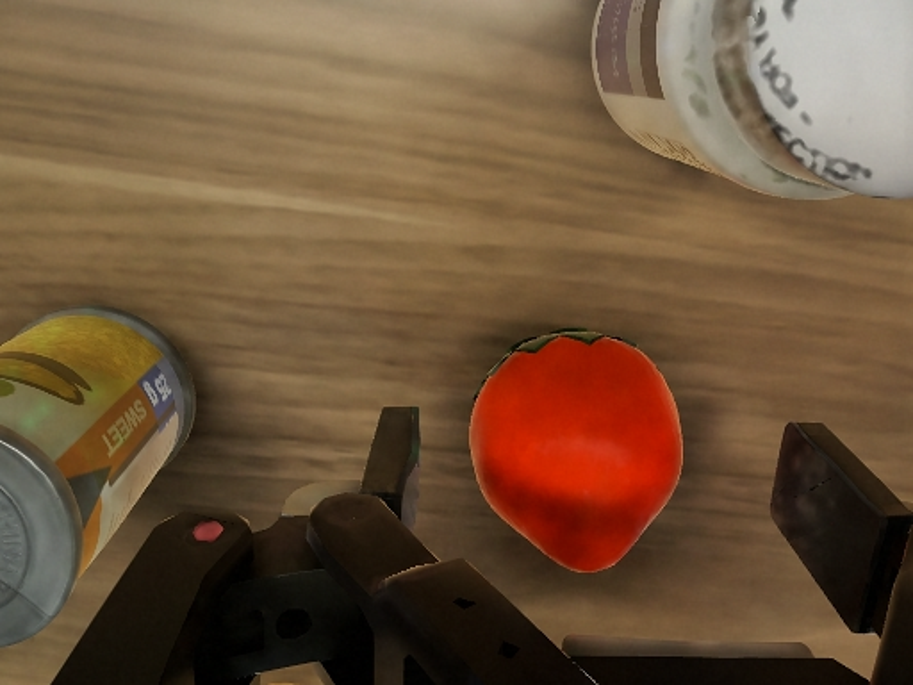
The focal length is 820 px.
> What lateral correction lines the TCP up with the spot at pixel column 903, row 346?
7.6cm to the right
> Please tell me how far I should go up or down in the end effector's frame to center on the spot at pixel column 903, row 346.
1.1cm up
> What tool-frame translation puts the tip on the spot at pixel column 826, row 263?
5.5cm to the right, 3.1cm up, 2.5cm forward
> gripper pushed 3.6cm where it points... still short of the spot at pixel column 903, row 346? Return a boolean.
false
